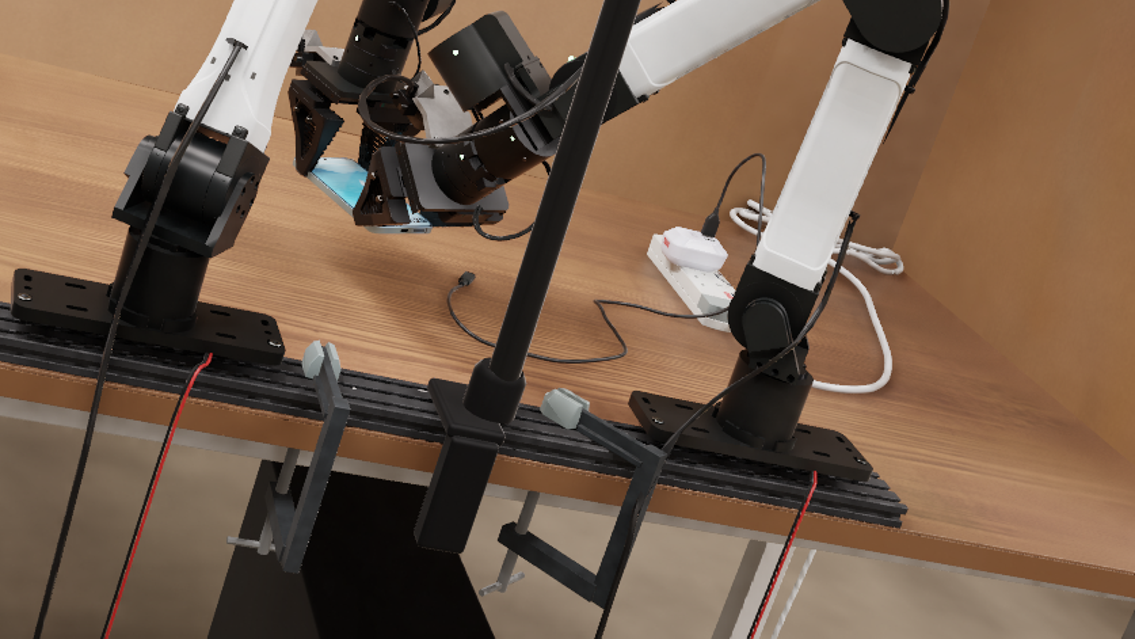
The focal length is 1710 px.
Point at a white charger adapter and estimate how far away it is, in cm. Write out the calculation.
Position in the image: (682, 243)
Opposite edges: (661, 242), (726, 258)
Size in pixels = √((726 − 661)² + (258 − 242)²) = 67 px
Real size ≈ 7.2 cm
Depth = focal length × real size ÷ size in pixels = 1710 × 7.2 ÷ 67 = 183.8 cm
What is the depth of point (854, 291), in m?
2.080
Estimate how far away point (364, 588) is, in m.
1.708
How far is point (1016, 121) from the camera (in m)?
2.085
